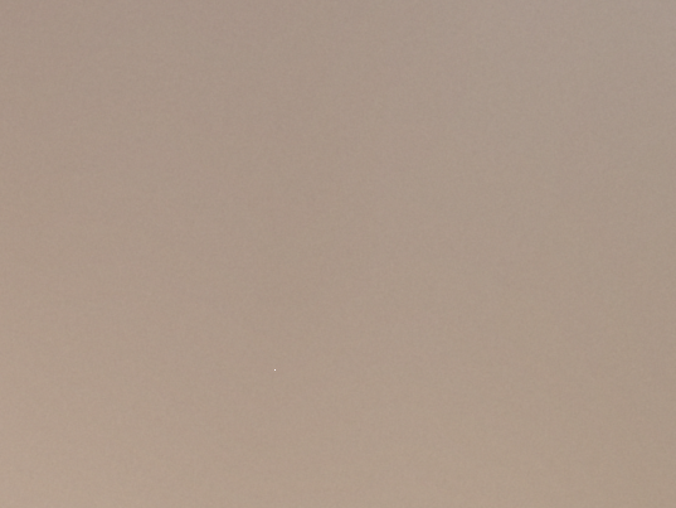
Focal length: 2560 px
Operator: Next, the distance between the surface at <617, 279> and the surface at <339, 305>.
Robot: approximately 0.24 m
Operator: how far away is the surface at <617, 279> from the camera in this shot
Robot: approximately 1.70 m
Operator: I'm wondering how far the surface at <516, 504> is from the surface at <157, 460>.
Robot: approximately 0.33 m
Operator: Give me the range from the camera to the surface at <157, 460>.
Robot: approximately 2.07 m
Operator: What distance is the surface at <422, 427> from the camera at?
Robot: approximately 1.89 m
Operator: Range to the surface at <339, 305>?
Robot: approximately 1.85 m
